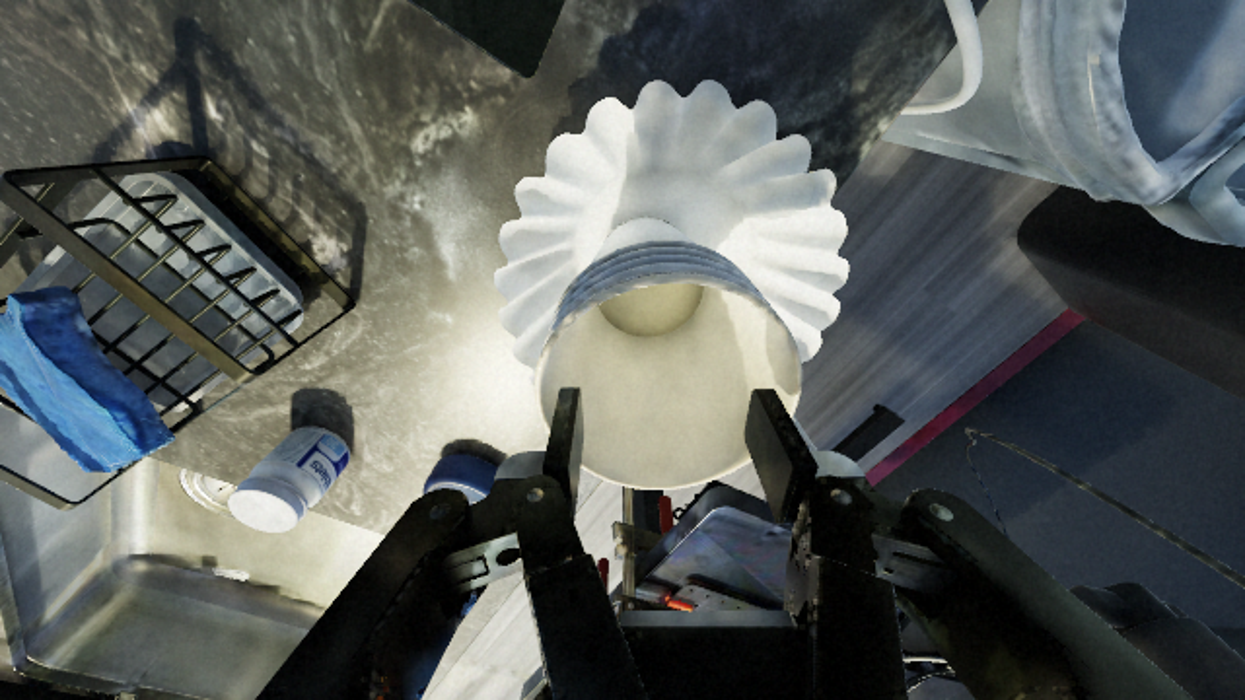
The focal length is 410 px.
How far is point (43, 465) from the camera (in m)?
0.434
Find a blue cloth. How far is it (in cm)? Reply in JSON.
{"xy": [106, 436], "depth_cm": 24.1}
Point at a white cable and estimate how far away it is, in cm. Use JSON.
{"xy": [969, 86], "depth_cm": 22.6}
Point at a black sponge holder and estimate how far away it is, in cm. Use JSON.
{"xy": [30, 216], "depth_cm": 16.3}
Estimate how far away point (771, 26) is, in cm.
20.7
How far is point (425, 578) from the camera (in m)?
0.077
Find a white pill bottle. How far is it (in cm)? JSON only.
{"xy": [314, 454], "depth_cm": 31.1}
